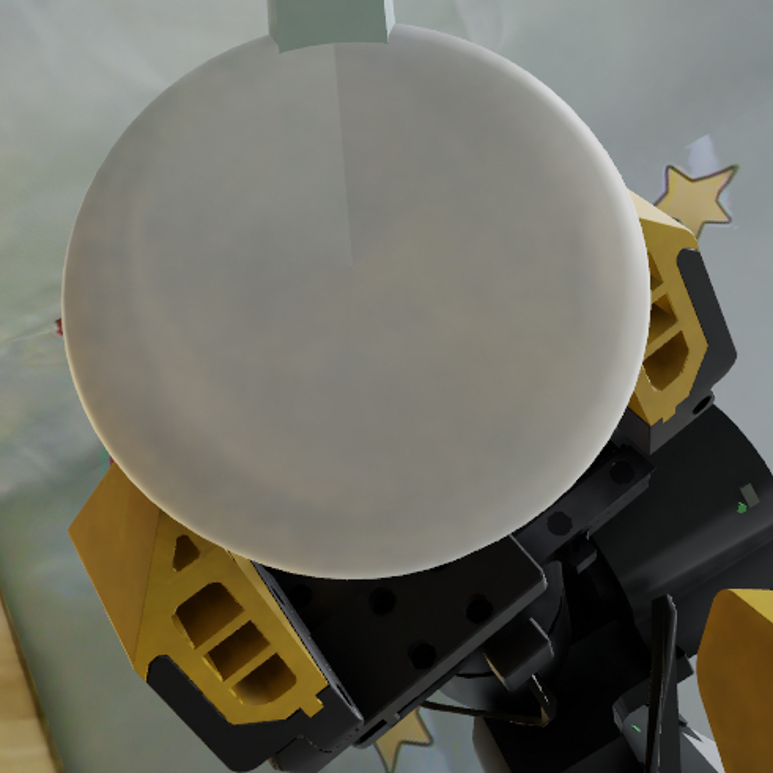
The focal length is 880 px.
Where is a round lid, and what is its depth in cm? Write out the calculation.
Position in the image: (351, 191)
Edge pixels: (136, 486), (540, 81)
Size in pixels = √((540 − 136)² + (486 − 81)²) = 572 px
True size ≈ 8.3 cm
Distance = focal length × true size / size in pixels = 880 × 8.3 / 572 = 12.8 cm
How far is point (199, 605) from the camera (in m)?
0.163
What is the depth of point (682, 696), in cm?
53.9
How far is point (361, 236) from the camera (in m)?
0.127
